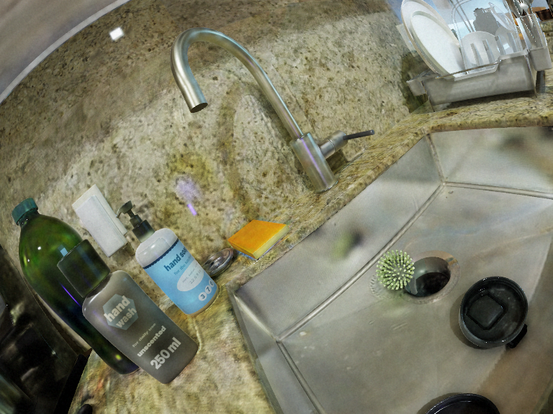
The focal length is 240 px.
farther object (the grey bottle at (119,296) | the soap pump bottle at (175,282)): The soap pump bottle.
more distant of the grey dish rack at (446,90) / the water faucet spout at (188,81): The grey dish rack.
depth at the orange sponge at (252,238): 40.1 cm.
